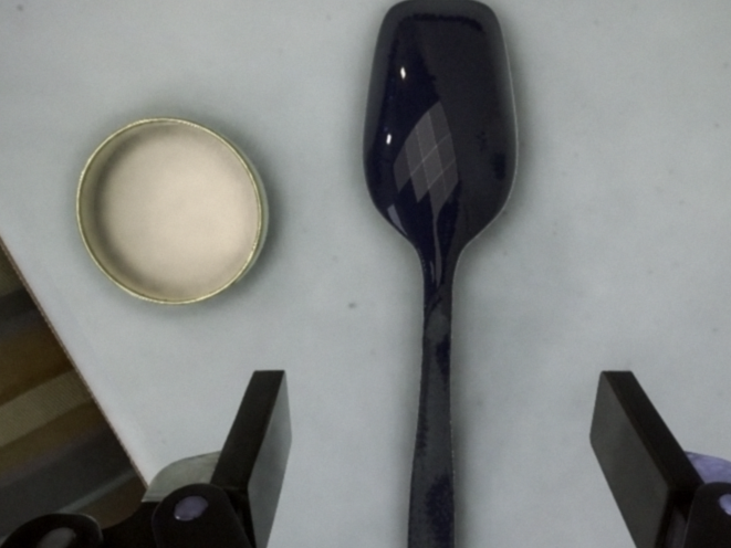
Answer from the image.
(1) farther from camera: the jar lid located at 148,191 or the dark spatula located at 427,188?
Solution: jar lid
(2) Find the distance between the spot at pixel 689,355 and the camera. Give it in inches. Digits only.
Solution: 8.3
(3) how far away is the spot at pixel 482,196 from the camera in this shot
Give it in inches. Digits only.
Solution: 7.3
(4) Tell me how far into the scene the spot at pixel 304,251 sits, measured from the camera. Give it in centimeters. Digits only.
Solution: 21.5
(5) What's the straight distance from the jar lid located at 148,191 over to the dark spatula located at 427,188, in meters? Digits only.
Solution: 0.103
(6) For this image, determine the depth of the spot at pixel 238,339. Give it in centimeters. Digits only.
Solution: 22.2
